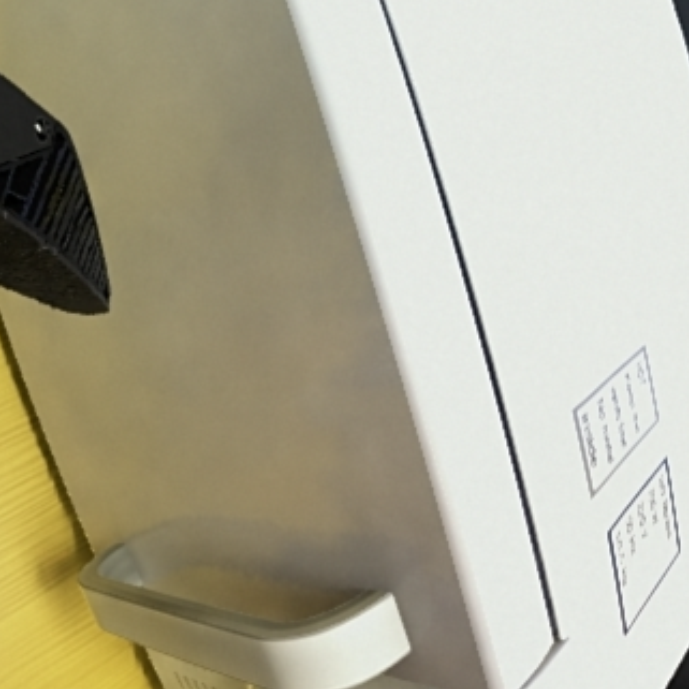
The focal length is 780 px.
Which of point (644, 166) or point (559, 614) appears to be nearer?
point (559, 614)

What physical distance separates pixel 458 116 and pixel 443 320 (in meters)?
0.059

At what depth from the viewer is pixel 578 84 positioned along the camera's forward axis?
27.1cm

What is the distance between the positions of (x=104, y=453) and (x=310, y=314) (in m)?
0.153

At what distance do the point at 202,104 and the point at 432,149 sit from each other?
0.064m

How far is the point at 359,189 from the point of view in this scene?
185 mm

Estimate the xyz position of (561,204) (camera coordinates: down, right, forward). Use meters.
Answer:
(-0.047, 0.071, 0.249)

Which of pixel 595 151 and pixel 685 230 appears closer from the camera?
pixel 595 151

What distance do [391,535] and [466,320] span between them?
0.063 m

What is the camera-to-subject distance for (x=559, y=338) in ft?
0.782

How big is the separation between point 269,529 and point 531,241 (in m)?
0.125

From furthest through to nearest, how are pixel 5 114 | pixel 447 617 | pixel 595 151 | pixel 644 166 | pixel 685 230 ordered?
pixel 685 230, pixel 644 166, pixel 595 151, pixel 447 617, pixel 5 114

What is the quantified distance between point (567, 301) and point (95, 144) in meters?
0.164

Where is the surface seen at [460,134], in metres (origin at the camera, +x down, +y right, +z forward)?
(-0.059, 0.032, 0.212)

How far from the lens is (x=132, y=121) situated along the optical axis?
9.12 inches

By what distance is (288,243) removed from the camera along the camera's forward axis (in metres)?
0.204

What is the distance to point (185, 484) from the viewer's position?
280mm

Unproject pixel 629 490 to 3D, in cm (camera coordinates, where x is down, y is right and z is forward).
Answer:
(5.2, 10.5, 26.9)

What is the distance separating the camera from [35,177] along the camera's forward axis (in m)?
0.139

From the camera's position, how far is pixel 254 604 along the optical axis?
27.7 cm

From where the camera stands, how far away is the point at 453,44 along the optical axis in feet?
0.706

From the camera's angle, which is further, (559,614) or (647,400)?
(647,400)

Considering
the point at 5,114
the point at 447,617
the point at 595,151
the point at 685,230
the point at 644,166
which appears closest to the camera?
the point at 5,114
